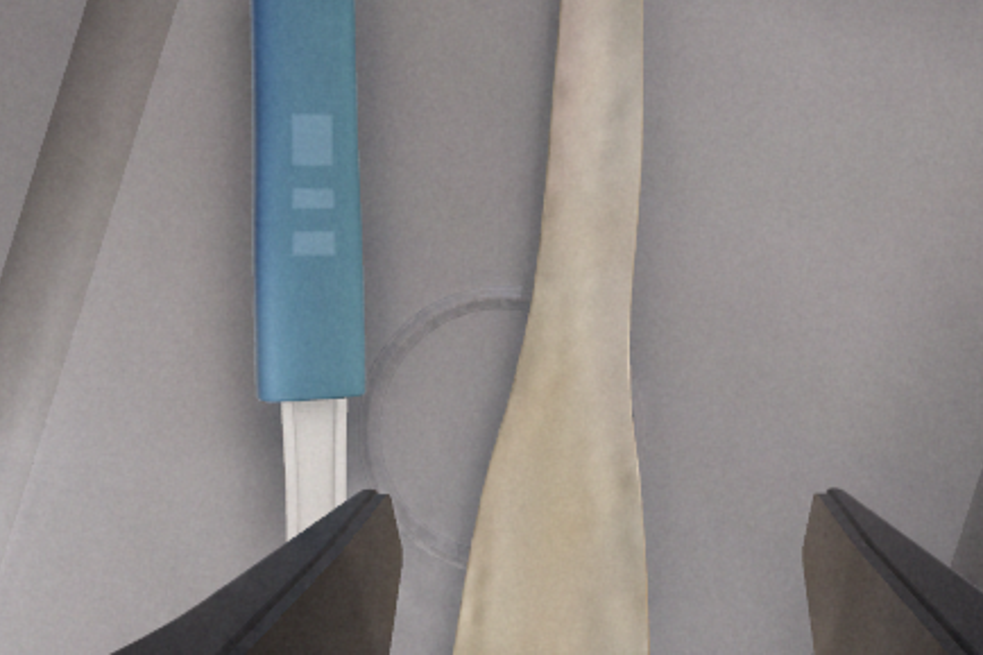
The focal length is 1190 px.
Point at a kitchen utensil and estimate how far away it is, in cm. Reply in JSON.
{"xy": [322, 143], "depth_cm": 15.5}
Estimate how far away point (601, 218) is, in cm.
16.3
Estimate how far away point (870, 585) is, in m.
0.090
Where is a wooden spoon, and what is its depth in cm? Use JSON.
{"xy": [544, 504], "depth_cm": 16.4}
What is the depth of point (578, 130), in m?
0.162
